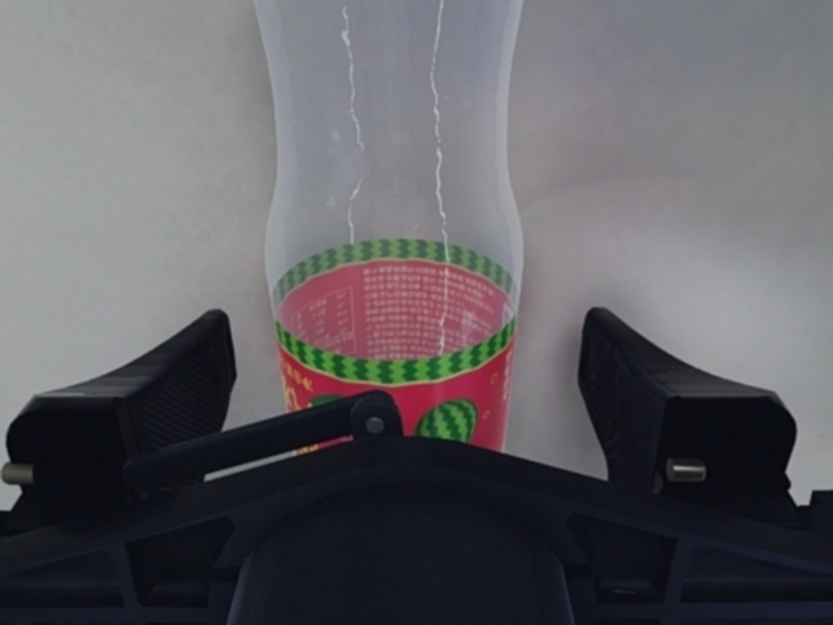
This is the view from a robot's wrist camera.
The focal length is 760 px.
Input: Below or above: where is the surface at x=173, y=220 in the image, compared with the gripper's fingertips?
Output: Above.
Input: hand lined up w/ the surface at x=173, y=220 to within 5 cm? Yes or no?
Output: No.
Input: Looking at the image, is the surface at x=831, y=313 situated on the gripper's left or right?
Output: right
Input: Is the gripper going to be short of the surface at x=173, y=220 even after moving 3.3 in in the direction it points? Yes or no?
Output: No.
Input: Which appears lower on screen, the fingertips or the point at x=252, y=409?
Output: The point at x=252, y=409.
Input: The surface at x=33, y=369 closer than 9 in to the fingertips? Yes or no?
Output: Yes.
